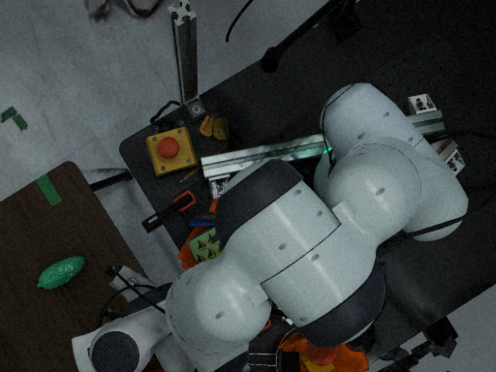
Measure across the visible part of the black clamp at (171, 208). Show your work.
True span ≈ 11.0 cm
Edge pixels: (144, 227), (193, 194)
Span in the image = sqrt((193 - 144)^2 + (227 - 194)^2) = 59 px
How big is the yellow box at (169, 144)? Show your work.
True span ≈ 9.7 cm
Edge pixels: (162, 122), (178, 172)
Span in the image = sqrt((178 - 162)^2 + (172 - 122)^2) = 52 px
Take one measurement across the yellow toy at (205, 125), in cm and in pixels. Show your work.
True span ≈ 3.8 cm
Edge pixels: (205, 135), (207, 115)
Span in the image = sqrt((207 - 205)^2 + (135 - 115)^2) = 20 px
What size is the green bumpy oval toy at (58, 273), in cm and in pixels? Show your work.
True span ≈ 10.1 cm
Edge pixels: (38, 287), (84, 256)
Span in the image = sqrt((84 - 38)^2 + (287 - 256)^2) = 55 px
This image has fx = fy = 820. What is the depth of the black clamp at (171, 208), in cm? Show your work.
Distance = focal length * true span / span in the image = 820 * 11.0 / 59 = 152.9 cm
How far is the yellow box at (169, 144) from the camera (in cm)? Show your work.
Distance = focal length * true span / span in the image = 820 * 9.7 / 52 = 153.0 cm
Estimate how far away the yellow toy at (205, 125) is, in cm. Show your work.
Distance = focal length * true span / span in the image = 820 * 3.8 / 20 = 155.8 cm
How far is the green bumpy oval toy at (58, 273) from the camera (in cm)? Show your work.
Distance = focal length * true span / span in the image = 820 * 10.1 / 55 = 150.6 cm
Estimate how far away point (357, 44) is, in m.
1.579
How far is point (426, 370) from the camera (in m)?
2.238
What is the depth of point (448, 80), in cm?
158.0
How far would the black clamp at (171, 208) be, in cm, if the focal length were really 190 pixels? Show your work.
Distance = focal length * true span / span in the image = 190 * 11.0 / 59 = 35.4 cm
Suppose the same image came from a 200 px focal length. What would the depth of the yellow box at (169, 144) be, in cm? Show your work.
Distance = focal length * true span / span in the image = 200 * 9.7 / 52 = 37.3 cm
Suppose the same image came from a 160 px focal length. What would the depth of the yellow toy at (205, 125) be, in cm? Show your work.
Distance = focal length * true span / span in the image = 160 * 3.8 / 20 = 30.4 cm
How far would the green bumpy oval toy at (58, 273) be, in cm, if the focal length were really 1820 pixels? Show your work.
Distance = focal length * true span / span in the image = 1820 * 10.1 / 55 = 334.2 cm
